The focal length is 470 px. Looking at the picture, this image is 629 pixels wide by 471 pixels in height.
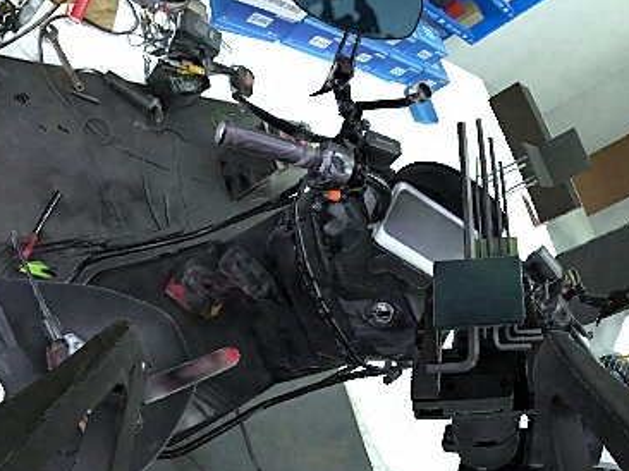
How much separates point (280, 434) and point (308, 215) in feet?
3.237

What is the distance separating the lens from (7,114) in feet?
3.991

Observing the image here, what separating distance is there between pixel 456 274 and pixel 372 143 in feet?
1.162

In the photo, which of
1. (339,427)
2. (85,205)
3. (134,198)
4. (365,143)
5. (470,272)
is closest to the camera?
(470,272)

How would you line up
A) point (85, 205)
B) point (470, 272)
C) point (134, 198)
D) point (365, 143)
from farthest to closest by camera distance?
point (134, 198) > point (85, 205) > point (365, 143) > point (470, 272)

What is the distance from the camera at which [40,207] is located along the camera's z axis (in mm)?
1236

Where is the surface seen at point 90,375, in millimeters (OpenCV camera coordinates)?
(-42, 28, 81)

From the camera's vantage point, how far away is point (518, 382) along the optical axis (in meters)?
0.310

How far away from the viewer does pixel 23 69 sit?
128.3cm

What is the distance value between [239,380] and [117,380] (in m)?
1.077

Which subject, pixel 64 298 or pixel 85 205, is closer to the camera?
pixel 64 298

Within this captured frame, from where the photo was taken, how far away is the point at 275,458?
4.967 ft

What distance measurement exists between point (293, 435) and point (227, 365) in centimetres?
112.6

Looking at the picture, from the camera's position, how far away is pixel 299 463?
157.0 cm

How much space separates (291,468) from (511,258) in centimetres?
152.2

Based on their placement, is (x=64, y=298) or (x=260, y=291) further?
(x=260, y=291)

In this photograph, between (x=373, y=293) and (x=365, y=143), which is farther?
(x=373, y=293)

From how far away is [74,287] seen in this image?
0.531 metres

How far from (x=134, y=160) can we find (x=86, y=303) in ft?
3.644

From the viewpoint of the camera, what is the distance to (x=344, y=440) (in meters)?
1.748

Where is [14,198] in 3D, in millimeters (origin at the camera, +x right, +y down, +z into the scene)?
(-869, -61, 1181)

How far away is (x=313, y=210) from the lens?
920 millimetres

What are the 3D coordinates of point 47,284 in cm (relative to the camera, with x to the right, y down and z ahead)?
(-32.1, 7.3, 51.0)
